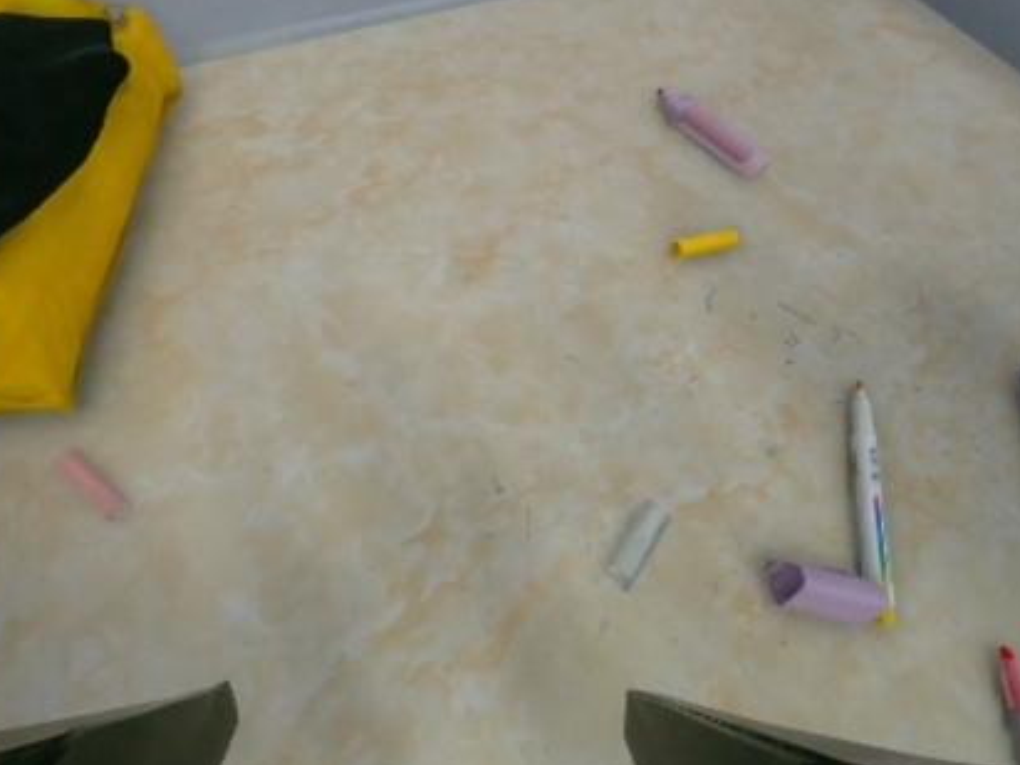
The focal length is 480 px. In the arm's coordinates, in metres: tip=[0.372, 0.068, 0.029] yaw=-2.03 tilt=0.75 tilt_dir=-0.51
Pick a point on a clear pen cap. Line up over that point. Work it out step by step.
Clear pen cap: at (639, 550)
Going straight down, the gripper lands at: (419, 653)
Error right in the picture ~ 0.103 m
Error up in the picture ~ 0.044 m
Picture right, in the arm's axes = (cos(yaw), sin(yaw)) = (cos(-2.03), sin(-2.03)) = (-0.443, -0.896)
Picture up, in the arm's axes = (-sin(yaw), cos(yaw)) = (0.896, -0.443)
Move = error right * picture right + error up * picture up = 0.103 * (-0.443, -0.896) + 0.044 * (0.896, -0.443) = (-0.006, -0.112) m
New position = tip + move = (0.372, 0.068) + (-0.006, -0.112) = (0.366, -0.044) m
Distance to move = sqrt((-0.006)**2 + (-0.112)**2) = 0.112 m
Lined up before the move (within 0.02 m)? 0.112 >= 0.02, so no
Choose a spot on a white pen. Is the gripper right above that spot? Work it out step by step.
White pen: at (862, 432)
Going straight down, the gripper lands at: (419, 653)
Error right in the picture ~ 0.241 m
Error up in the picture ~ 0.111 m
Picture right, in the arm's axes = (cos(yaw), sin(yaw)) = (cos(-2.03), sin(-2.03)) = (-0.443, -0.896)
Picture up, in the arm's axes = (-sin(yaw), cos(yaw)) = (0.896, -0.443)
Move = error right * picture right + error up * picture up = 0.241 * (-0.443, -0.896) + 0.111 * (0.896, -0.443) = (-0.007, -0.265) m
New position = tip + move = (0.372, 0.068) + (-0.007, -0.265) = (0.365, -0.197) m
Distance to move = sqrt((-0.007)**2 + (-0.265)**2) = 0.265 m
Lined up (within 0.02 m)? 0.265 >= 0.02, so no
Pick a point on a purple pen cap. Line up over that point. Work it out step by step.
Purple pen cap: at (845, 595)
Going straight down, the gripper lands at: (419, 653)
Error right in the picture ~ 0.189 m
Error up in the picture ~ 0.024 m
Picture right, in the arm's axes = (cos(yaw), sin(yaw)) = (cos(-2.03), sin(-2.03)) = (-0.443, -0.896)
Picture up, in the arm's axes = (-sin(yaw), cos(yaw)) = (0.896, -0.443)
Move = error right * picture right + error up * picture up = 0.189 * (-0.443, -0.896) + 0.024 * (0.896, -0.443) = (-0.062, -0.180) m
New position = tip + move = (0.372, 0.068) + (-0.062, -0.180) = (0.310, -0.112) m
Distance to move = sqrt((-0.062)**2 + (-0.180)**2) = 0.190 m
Lined up before the move (within 0.02 m)? 0.190 >= 0.02, so no
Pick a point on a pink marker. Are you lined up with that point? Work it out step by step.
Pink marker: at (704, 117)
Going straight down, the gripper lands at: (419, 653)
Error right in the picture ~ 0.200 m
Error up in the picture ~ 0.356 m
Picture right, in the arm's axes = (cos(yaw), sin(yaw)) = (cos(-2.03), sin(-2.03)) = (-0.443, -0.896)
Picture up, in the arm's axes = (-sin(yaw), cos(yaw)) = (0.896, -0.443)
Move = error right * picture right + error up * picture up = 0.200 * (-0.443, -0.896) + 0.356 * (0.896, -0.443) = (0.230, -0.337) m
New position = tip + move = (0.372, 0.068) + (0.230, -0.337) = (0.602, -0.269) m
Distance to move = sqrt(0.230**2 + (-0.337)**2) = 0.408 m
Lined up (within 0.02 m)? 0.408 >= 0.02, so no
